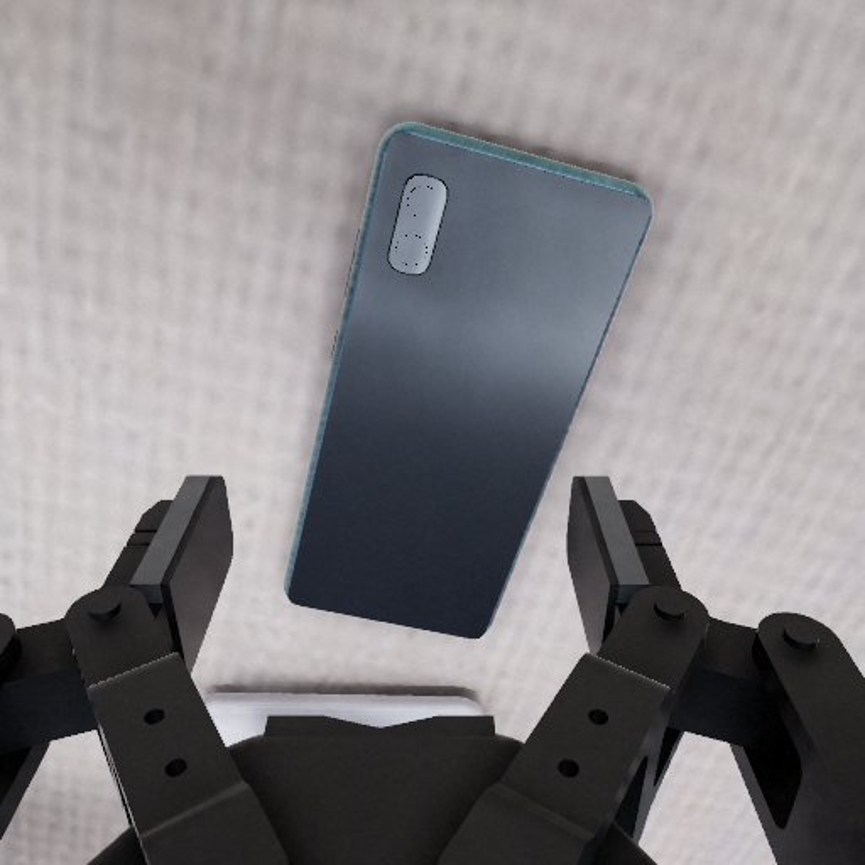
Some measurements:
Operator: Is the smartphone at [462, 313] beyond where the jaws end up after a 4 inches advance along their pointing direction?
Robot: No
Operator: Work out how the tool tip must move in its own frame to touch the spot at [193, 59]. I need it in inches.
Robot: Left 2.1 inches, up 3.2 inches, forward 3.0 inches
Operator: Quick one: fingertip distance to the spot at [262, 429]? I need it in inches.
Robot: 3.7 inches
Operator: How far forward of the tool tip is the spot at [404, 191], along the tool axis? I need it in inches.
Robot: 2.6 inches
Operator: If the gripper were to line up with the smartphone at [462, 313], would it shift left or right?
Robot: Right
Operator: Give the up/down error between the gripper's forward axis and the smartphone at [462, 313], measured in the wrist camera view. I need it in inches.
Robot: Up 0.8 inches
